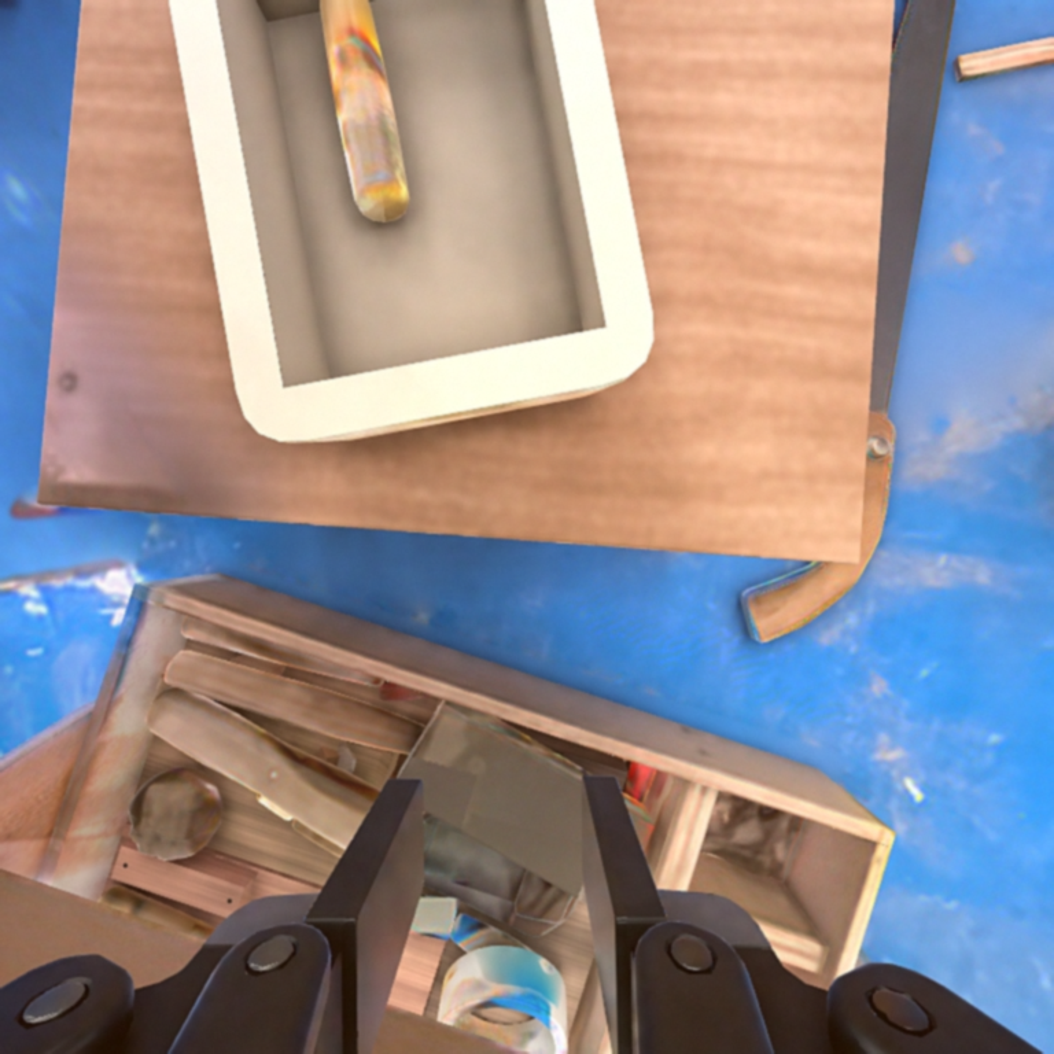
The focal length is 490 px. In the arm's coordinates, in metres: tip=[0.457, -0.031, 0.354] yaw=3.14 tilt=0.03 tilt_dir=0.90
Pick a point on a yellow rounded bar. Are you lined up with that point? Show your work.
Yellow rounded bar: at (375, 125)
Going straight down, the gripper lands at: (526, 612)
Gap right in the picture: about -0.041 m
Gap up in the picture: about 0.185 m
Picture right, in the arm's axes = (cos(yaw), sin(yaw)) = (cos(3.14), sin(3.14)) = (-1.000, 0.002)
Picture up, in the arm's axes = (-sin(yaw), cos(yaw)) = (-0.002, -1.000)
Move = gap right * picture right + gap up * picture up = -0.041 * (-1.000, 0.002) + 0.185 * (-0.002, -1.000) = (0.041, -0.185) m
Goal = tip + move = (0.457, -0.031) + (0.041, -0.185) = (0.498, -0.216) m
Distance to move = sqrt(0.041^2 + (-0.185)^2) = 0.189 m
Lined up (within 0.02 m)? 0.189 >= 0.02, so no
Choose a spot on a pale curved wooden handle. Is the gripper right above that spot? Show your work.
Pale curved wooden handle: at (199, 730)
Going straight down, the gripper lands at: (526, 612)
Gap right in the picture: about -0.195 m
Gap up in the picture: about -0.058 m
Picture right, in the arm's axes = (cos(yaw), sin(yaw)) = (cos(3.14), sin(3.14)) = (-1.000, 0.002)
Picture up, in the arm's axes = (-sin(yaw), cos(yaw)) = (-0.002, -1.000)
Move = gap right * picture right + gap up * picture up = -0.195 * (-1.000, 0.002) + (-0.058) * (-0.002, -1.000) = (0.195, 0.058) m
Goal = tip + move = (0.457, -0.031) + (0.195, 0.058) = (0.652, 0.027) m
Distance to move = sqrt(0.195^2 + 0.058^2) = 0.203 m
Lined up (within 0.02 m)? 0.203 >= 0.02, so no
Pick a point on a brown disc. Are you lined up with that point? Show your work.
Brown disc: at (172, 810)
Going straight down, the gripper lands at: (526, 612)
Gap right in the picture: about -0.226 m
Gap up in the picture: about -0.116 m
Picture right, in the arm's axes = (cos(yaw), sin(yaw)) = (cos(3.14), sin(3.14)) = (-1.000, 0.002)
Picture up, in the arm's axes = (-sin(yaw), cos(yaw)) = (-0.002, -1.000)
Move = gap right * picture right + gap up * picture up = -0.226 * (-1.000, 0.002) + (-0.116) * (-0.002, -1.000) = (0.226, 0.116) m
Goal = tip + move = (0.457, -0.031) + (0.226, 0.116) = (0.683, 0.085) m
Distance to move = sqrt(0.226^2 + 0.116^2) = 0.254 m
Lined up (within 0.02 m)? 0.254 >= 0.02, so no
